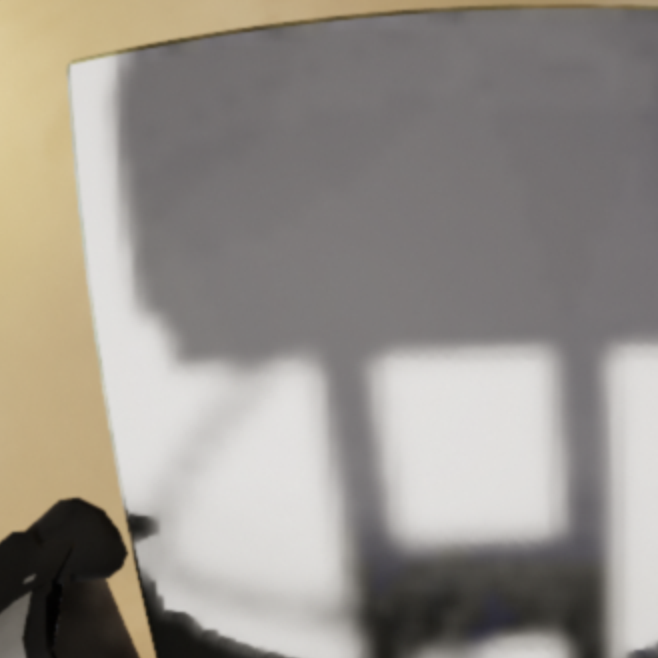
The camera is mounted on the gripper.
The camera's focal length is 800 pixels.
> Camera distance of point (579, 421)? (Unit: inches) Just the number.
3.7
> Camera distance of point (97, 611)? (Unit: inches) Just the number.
3.7
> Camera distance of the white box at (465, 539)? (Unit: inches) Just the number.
3.8
